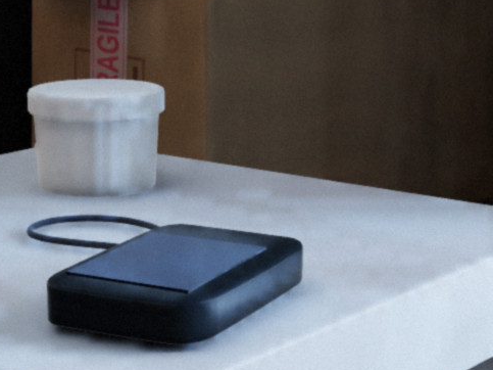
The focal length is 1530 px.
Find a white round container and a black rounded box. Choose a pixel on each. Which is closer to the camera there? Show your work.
White round container: pixel (82, 121), depth ~ 77.2 cm
Black rounded box: pixel (201, 287), depth ~ 54.9 cm
Comparison: 54.9 < 77.2
Closer to the camera: black rounded box
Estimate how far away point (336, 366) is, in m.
0.577
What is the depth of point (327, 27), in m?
1.080
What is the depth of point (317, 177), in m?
1.108
